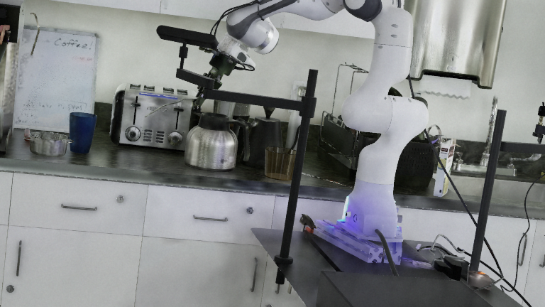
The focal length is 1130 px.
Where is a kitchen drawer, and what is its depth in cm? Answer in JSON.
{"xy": [77, 211], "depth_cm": 343.0}
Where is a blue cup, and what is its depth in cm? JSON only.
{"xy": [84, 135], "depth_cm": 353.7}
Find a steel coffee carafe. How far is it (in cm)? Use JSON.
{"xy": [200, 151], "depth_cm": 354.2}
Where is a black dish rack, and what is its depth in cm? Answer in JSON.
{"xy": [338, 158], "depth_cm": 401.9}
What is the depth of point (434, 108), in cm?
421.1
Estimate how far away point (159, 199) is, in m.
3.469
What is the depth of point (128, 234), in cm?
348.0
